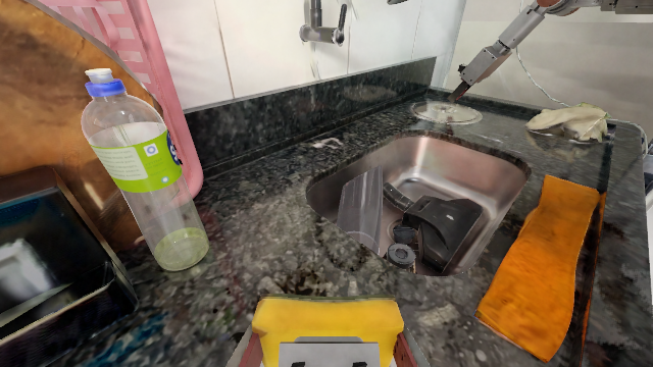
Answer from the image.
Tell me the distance from the camera to the orange cloth strip at column 533, row 309. -> about 28cm
What distance separates point column 129, row 354 from the camera? -> about 24cm
what is distance of the clear bottle at column 110, row 133 to the camera -> about 21cm
What depth does the camera see the cream cloth at column 574, row 126 at? -> about 64cm
I'd like to know the distance between the black vacuum floor nozzle at column 447, row 230 and the clear bottle at column 110, row 133. -> about 57cm
how far between point column 30, row 300 and the orange cloth strip at column 533, row 309 -> about 51cm
